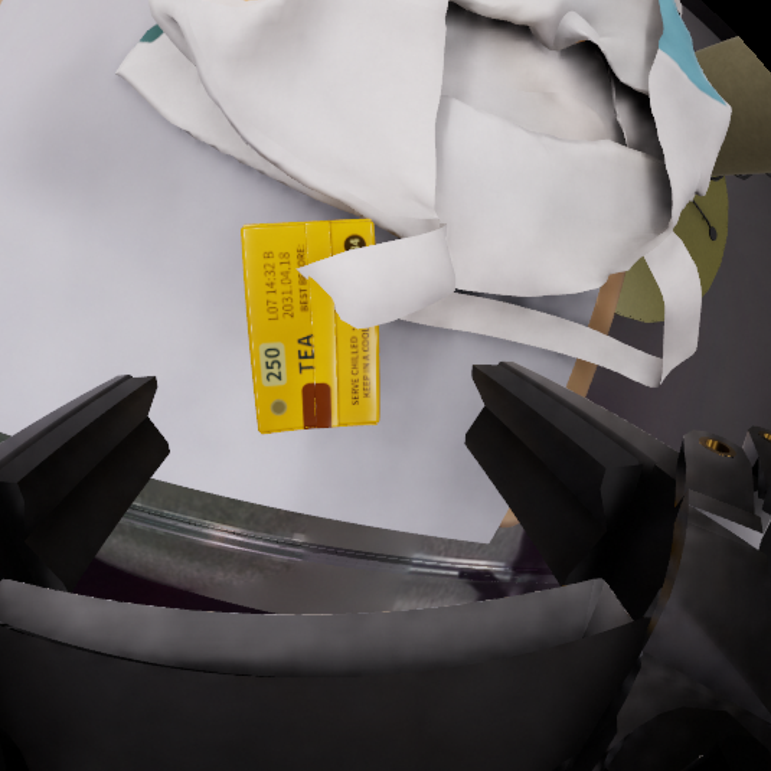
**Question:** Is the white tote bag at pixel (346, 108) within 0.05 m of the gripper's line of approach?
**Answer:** No

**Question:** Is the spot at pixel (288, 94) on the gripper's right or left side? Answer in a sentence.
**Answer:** The lateral correction needed for the spot at pixel (288, 94) is to the left.

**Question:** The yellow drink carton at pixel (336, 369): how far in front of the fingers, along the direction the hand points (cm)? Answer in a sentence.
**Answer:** Along where the gripper points, the separation between its tips and the yellow drink carton at pixel (336, 369) is 1.0 cm.

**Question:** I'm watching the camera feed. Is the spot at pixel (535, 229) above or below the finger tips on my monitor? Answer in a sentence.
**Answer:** In the camera image, the spot at pixel (535, 229) is above the finger tips.

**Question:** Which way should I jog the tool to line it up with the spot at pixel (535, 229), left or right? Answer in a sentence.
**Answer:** From the hand's current position, the spot at pixel (535, 229) is to the right.

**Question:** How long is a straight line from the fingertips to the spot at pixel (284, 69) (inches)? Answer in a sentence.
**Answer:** The separation between the fingertips and the spot at pixel (284, 69) measures 5.1 in.

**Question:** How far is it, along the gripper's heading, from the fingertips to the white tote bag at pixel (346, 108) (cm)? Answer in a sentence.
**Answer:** The along-axis distance from the fingertips to the white tote bag at pixel (346, 108) works out to 5.1 cm.

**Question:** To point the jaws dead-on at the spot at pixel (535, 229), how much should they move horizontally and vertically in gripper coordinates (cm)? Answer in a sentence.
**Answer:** Aligning the claw with the spot at pixel (535, 229) in the gripper's own frame takes 10.5 cm right and 6.1 cm up.

